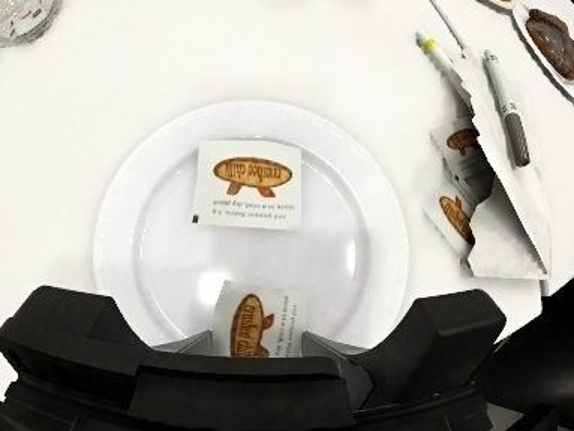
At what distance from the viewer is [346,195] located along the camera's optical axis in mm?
178

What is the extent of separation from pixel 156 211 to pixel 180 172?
28 mm

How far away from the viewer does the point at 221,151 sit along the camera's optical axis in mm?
165

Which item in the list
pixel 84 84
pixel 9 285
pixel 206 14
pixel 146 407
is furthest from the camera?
pixel 206 14

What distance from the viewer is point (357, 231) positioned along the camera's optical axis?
0.177 m

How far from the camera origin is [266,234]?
17.1 cm

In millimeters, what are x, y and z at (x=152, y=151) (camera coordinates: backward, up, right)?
(-162, 38, -81)

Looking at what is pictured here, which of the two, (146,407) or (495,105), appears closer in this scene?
(146,407)

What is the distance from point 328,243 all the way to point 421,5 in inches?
11.03

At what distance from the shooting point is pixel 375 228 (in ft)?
0.566

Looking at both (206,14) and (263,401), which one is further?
(206,14)

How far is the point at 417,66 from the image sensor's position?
21.6 cm

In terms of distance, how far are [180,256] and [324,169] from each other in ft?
0.331

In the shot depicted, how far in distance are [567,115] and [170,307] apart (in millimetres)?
476

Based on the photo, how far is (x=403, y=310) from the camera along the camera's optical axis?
174mm

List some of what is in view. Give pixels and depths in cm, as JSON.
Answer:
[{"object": "condiment packet", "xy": [270, 198], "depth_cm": 16.7}, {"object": "clear bowl", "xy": [39, 9], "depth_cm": 15.1}]

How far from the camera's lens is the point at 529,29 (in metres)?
0.255

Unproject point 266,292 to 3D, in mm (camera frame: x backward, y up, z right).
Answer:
(-162, -44, -11)
